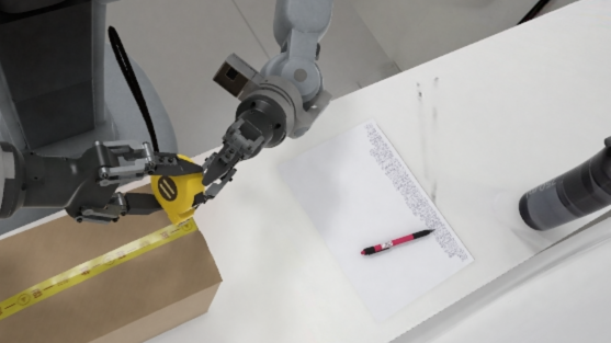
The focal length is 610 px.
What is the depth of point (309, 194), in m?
1.004
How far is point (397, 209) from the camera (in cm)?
102.1
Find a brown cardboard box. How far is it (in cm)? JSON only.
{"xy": [67, 323], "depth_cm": 68.0}
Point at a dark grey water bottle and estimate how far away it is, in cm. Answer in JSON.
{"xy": [576, 201], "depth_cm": 95.1}
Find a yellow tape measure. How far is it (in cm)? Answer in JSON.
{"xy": [183, 190], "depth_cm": 62.7}
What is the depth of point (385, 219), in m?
1.009
